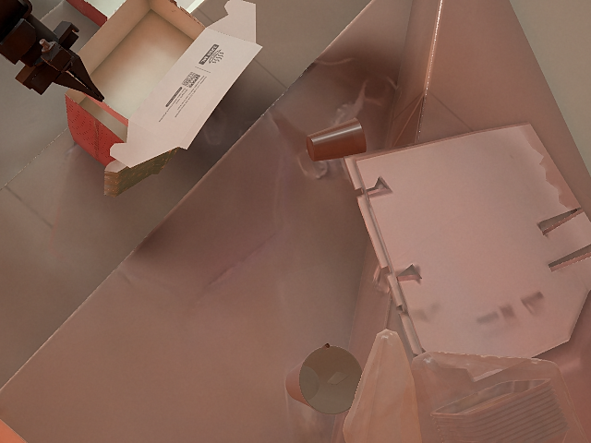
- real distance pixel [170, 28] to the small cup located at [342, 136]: 31.6 centimeters
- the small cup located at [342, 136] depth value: 119.1 centimeters
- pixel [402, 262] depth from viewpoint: 104.5 centimeters
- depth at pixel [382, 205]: 105.9 centimeters
